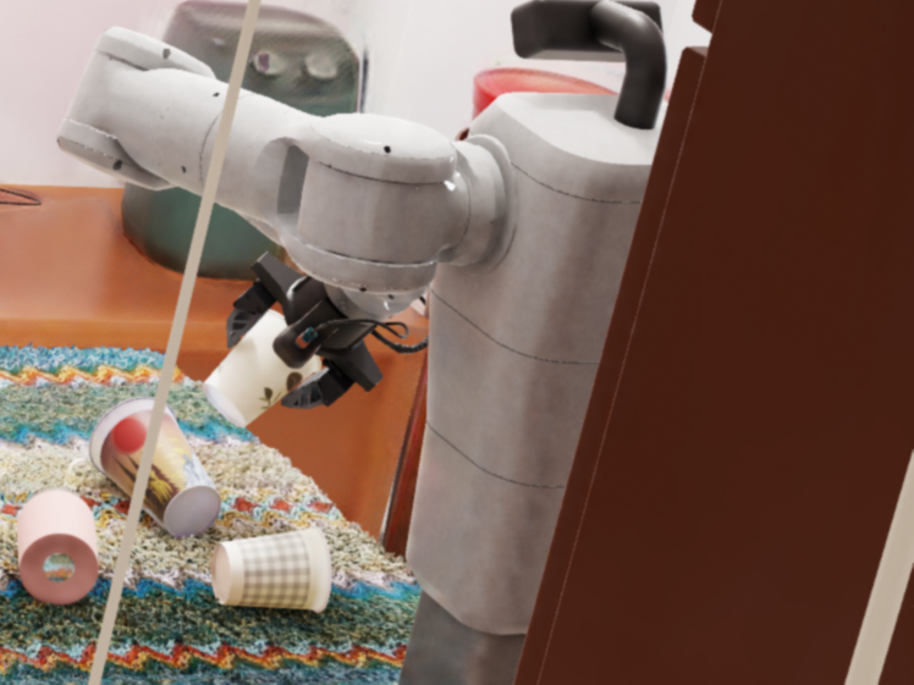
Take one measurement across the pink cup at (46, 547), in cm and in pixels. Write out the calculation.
Actual size ~ 6.5 cm
Endpoints: (18, 549), (96, 544)
Apparent size = sqrt((96 - 18)**2 + (549 - 544)**2) = 78 px
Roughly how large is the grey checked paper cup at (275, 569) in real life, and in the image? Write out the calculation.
Actual size ~ 10.7 cm
Endpoints: (211, 569), (331, 569)
Apparent size = 331 - 211 = 120 px
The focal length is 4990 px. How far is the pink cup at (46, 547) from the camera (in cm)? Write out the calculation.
Depth = focal length * actual size / apparent size = 4990 * 6.5 / 78 = 415.8 cm
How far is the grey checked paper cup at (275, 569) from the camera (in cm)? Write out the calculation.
Depth = focal length * actual size / apparent size = 4990 * 10.7 / 120 = 444.9 cm
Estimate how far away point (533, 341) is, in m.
3.854
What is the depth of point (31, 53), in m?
6.082
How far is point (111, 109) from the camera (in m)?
3.984
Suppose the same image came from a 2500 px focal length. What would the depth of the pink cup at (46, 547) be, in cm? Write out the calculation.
Depth = focal length * actual size / apparent size = 2500 * 6.5 / 78 = 208.3 cm
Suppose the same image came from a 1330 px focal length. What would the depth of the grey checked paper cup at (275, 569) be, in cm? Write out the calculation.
Depth = focal length * actual size / apparent size = 1330 * 10.7 / 120 = 118.6 cm
